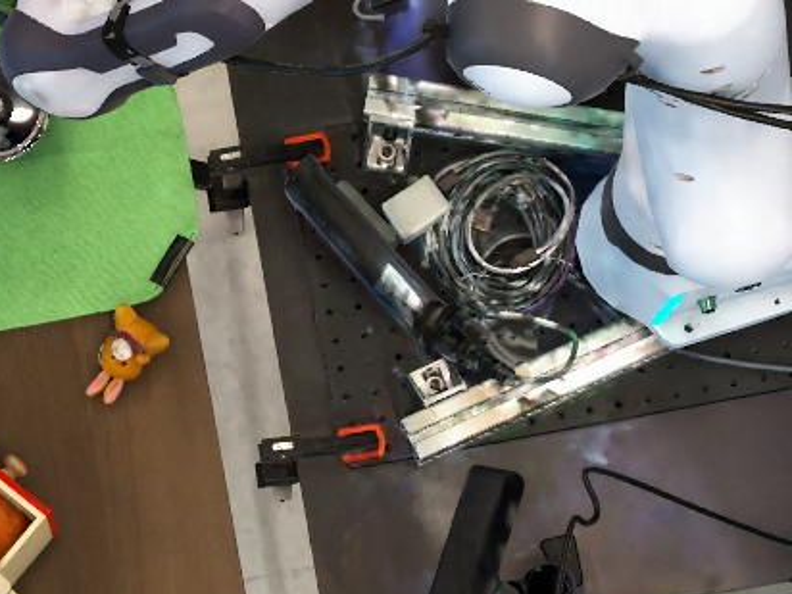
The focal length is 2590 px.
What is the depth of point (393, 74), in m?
2.304
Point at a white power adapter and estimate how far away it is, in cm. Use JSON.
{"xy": [404, 214], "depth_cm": 224.2}
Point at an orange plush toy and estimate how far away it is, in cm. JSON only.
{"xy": [127, 337], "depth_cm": 223.2}
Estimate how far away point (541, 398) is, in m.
2.184
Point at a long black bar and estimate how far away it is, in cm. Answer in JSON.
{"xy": [339, 223], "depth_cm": 220.8}
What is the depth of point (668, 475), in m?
2.222
